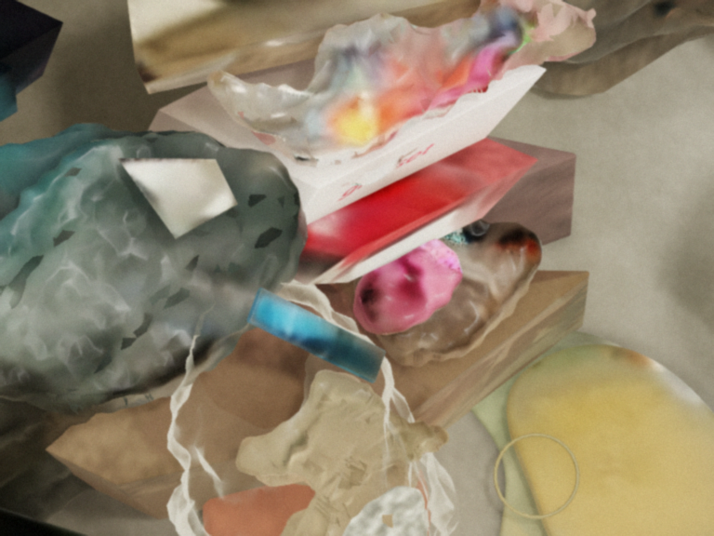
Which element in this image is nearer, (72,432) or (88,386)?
(88,386)

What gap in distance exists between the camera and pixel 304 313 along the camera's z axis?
1.333m

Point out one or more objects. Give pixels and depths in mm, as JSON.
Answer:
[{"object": "white paper", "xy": [164, 185], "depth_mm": 1305}, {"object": "red box", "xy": [442, 192], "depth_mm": 1383}, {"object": "thin yellow bangle", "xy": [546, 515], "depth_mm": 1582}]

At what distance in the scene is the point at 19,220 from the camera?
132.0cm

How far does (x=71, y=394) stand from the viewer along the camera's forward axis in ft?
4.428

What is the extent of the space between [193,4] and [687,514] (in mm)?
517

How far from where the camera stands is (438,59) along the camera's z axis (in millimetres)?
1286

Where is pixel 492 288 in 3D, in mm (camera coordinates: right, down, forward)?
(84, 12, 1441)

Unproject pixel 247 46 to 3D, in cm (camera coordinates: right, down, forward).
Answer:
(-6.2, -12.6, 132.1)

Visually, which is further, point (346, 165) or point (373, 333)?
point (373, 333)

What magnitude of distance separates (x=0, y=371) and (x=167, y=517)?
330 mm

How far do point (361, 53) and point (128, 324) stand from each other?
209mm

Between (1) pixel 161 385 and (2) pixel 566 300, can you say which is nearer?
(1) pixel 161 385

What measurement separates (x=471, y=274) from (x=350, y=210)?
0.351ft

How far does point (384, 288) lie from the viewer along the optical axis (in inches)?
55.78

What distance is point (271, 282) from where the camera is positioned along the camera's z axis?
1344 millimetres

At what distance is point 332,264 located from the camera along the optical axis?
1.360 m

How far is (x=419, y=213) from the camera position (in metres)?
1.371
